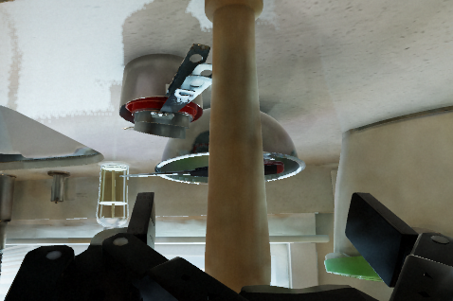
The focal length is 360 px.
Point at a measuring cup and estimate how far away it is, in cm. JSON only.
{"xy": [143, 117], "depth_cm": 34.3}
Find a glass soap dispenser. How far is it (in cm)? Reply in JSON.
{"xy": [111, 198], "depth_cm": 75.0}
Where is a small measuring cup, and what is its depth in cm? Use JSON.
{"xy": [172, 132], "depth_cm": 34.7}
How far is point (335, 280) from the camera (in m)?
0.755
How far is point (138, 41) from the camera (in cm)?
31.5
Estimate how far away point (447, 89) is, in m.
0.415
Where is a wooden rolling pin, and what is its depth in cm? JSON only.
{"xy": [231, 218], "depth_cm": 19.8}
